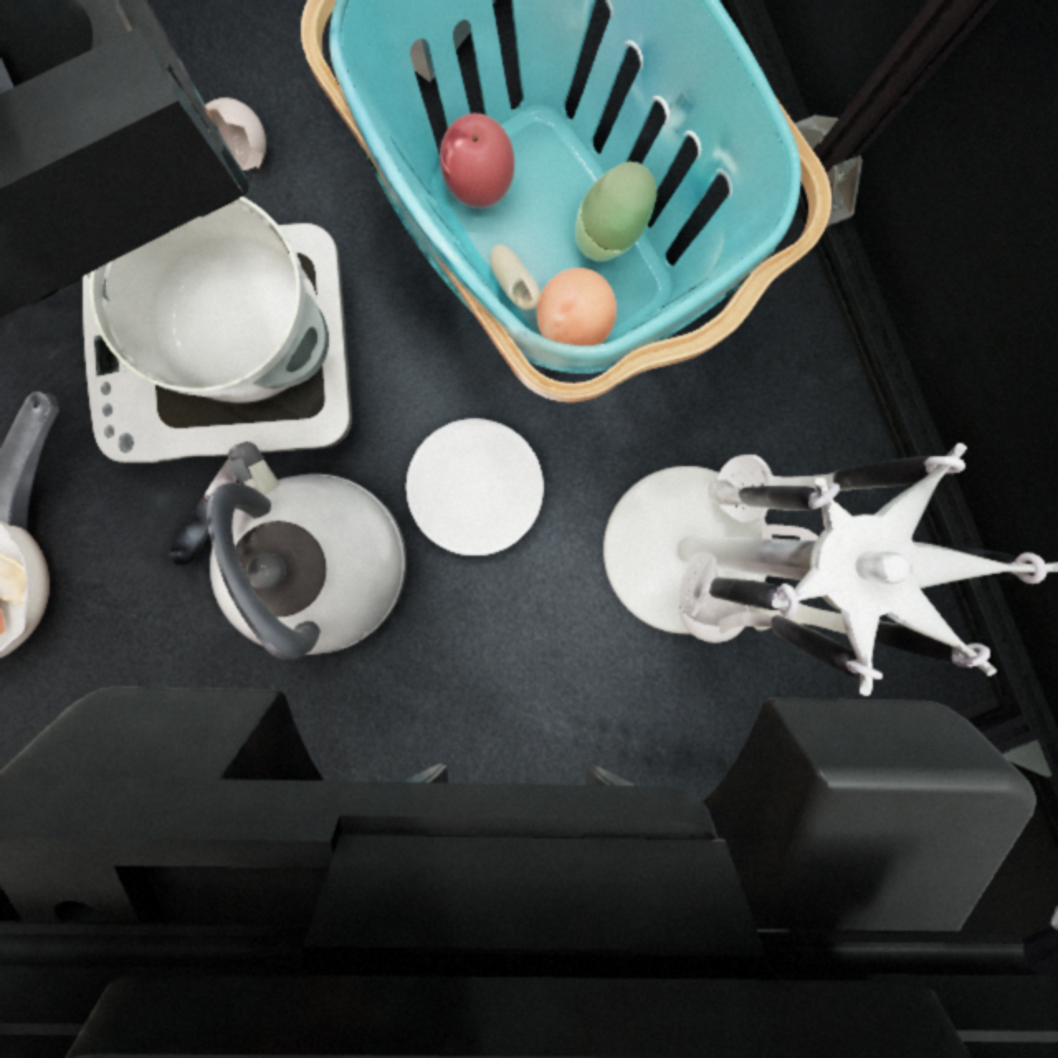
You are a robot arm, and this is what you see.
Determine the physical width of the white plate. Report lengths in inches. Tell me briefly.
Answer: Something like 3.9 inches.
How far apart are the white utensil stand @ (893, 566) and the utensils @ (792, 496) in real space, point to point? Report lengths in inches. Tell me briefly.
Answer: approx 1.7 inches
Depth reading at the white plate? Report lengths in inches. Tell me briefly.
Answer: About 15.5 inches from the camera.
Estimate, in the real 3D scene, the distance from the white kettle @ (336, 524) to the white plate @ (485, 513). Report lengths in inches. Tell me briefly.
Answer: I get 4.2 inches.
